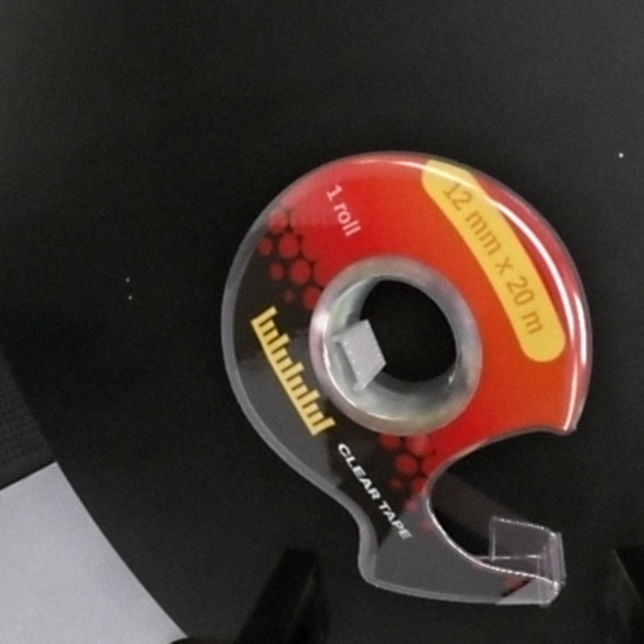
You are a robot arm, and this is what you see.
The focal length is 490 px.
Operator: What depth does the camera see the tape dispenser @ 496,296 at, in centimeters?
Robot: 7.2 centimeters from the camera.
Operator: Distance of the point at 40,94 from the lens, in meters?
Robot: 0.131 meters, roughly.
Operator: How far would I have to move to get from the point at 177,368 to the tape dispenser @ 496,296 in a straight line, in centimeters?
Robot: That's roughly 8.3 centimeters.
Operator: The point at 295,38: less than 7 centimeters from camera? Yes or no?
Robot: no
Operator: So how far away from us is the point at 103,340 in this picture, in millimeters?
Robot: Around 133 millimeters.
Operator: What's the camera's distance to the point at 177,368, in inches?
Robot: It's about 4.8 inches away.
